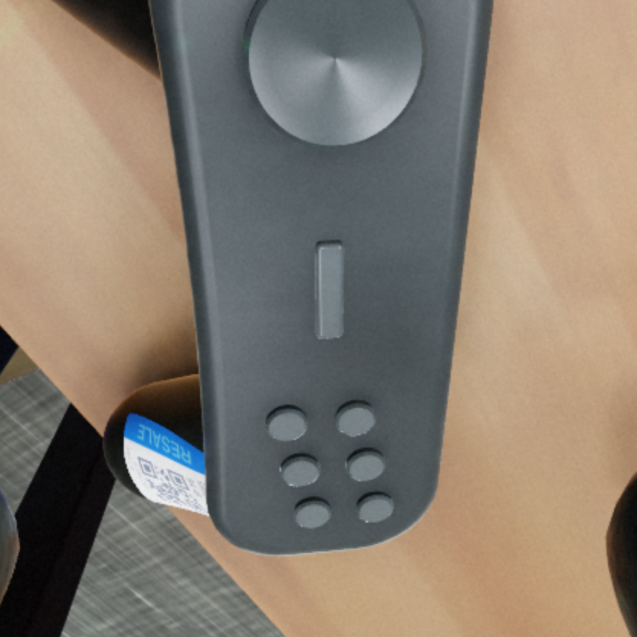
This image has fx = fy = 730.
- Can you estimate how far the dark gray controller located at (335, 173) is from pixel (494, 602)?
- Approximately 0.184 meters.
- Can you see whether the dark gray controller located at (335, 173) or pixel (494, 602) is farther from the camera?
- Pixel (494, 602) sits farther back.
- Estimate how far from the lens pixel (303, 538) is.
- Somewhere near 0.166 meters.
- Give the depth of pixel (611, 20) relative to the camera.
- I'd say 0.148 meters.
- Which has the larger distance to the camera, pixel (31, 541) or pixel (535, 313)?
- Pixel (31, 541) sits farther back.
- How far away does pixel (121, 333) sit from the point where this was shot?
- It's 0.193 meters away.
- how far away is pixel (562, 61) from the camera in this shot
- Close to 0.153 meters.
